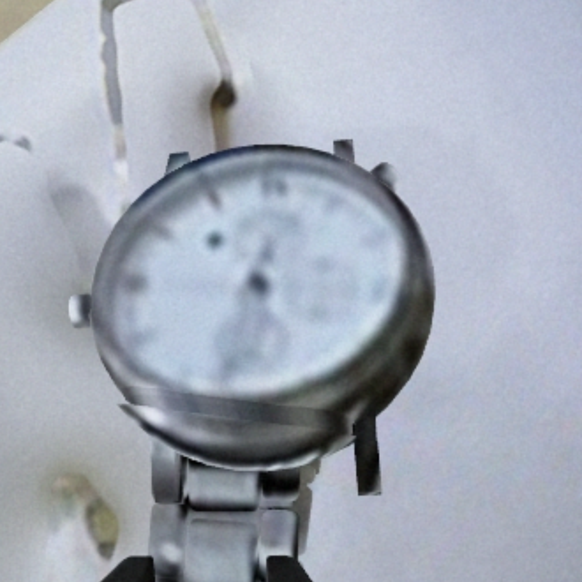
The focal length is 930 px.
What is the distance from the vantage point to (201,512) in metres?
0.10

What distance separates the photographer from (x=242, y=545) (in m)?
0.10

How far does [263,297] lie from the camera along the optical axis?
0.10 meters

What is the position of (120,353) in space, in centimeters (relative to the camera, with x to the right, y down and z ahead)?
(-1.9, 0.7, 10.1)

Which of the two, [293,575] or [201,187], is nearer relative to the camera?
[293,575]

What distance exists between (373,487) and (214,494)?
1.7cm

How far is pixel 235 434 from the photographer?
95 millimetres

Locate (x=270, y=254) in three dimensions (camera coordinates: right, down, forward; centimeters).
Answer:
(-0.2, -0.4, 10.6)

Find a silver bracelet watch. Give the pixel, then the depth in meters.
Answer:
(237, 408), 0.099 meters

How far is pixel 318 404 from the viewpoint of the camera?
95 mm

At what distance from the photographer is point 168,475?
0.10 meters

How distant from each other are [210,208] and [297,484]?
0.03m

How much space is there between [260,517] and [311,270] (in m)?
0.03

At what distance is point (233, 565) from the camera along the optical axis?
100mm

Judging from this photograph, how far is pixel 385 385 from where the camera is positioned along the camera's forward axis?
0.10 metres
